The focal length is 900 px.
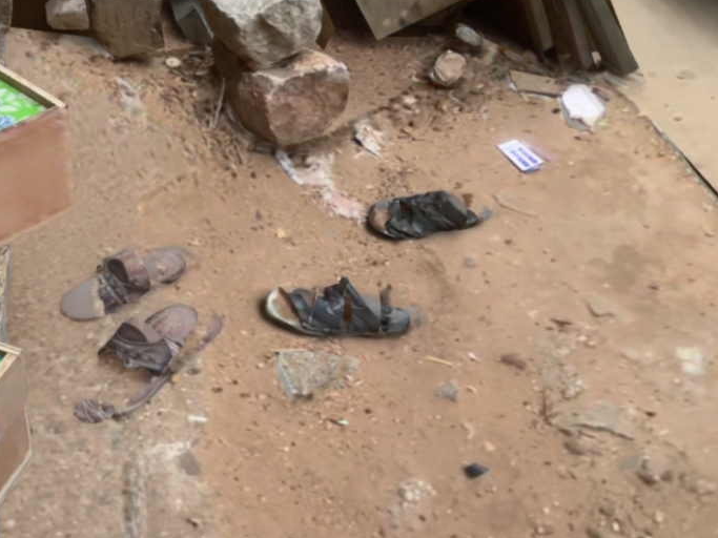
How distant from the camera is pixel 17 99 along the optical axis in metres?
1.317

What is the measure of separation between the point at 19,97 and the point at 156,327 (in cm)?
45.3

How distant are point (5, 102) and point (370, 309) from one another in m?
0.769

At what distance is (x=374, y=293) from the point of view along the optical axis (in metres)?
1.739

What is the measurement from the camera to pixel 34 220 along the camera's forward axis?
1.351m

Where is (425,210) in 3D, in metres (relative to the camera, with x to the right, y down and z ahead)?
(0.146, -0.129, 2.008)

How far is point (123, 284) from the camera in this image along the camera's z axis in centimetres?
157.5

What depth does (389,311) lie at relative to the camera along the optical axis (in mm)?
1798

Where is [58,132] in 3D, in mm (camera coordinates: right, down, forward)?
(-444, -201, 1303)

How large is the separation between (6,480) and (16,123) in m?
0.515

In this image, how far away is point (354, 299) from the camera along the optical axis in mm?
1731

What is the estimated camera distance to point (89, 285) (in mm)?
1601

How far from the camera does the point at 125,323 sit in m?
1.478

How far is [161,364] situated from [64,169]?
35.7cm

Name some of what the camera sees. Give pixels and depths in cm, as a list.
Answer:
- black sandal [391,316]: 178.7 cm
- brown sandal [128,271]: 158.9 cm
